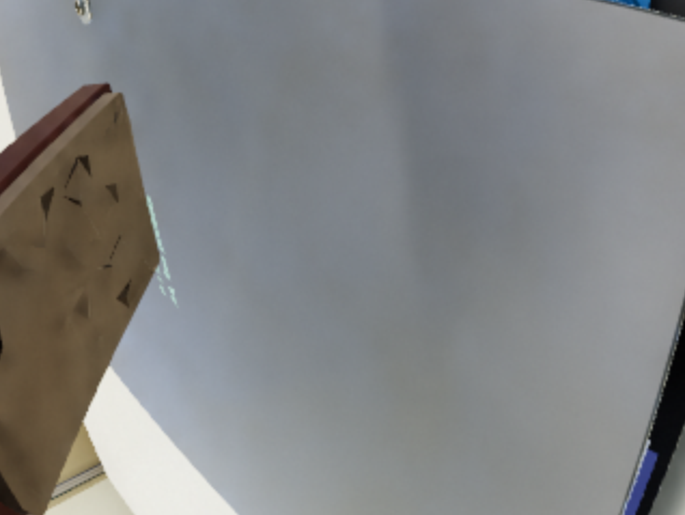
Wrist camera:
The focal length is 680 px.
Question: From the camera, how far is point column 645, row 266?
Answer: 2.6 inches

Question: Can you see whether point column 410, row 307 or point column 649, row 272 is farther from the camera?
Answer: point column 410, row 307

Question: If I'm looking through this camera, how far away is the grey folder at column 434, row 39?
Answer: 3.0 inches

